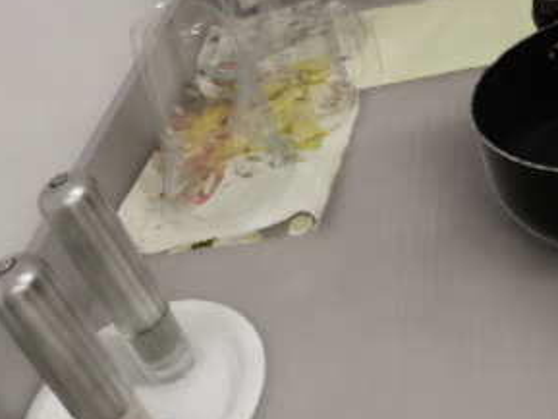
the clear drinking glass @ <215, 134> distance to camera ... 86.0 cm
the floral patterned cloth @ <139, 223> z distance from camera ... 96.0 cm
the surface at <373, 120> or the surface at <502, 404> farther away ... the surface at <373, 120>
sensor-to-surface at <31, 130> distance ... 87.2 cm
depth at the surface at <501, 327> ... 68.0 cm
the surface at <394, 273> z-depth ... 77.0 cm
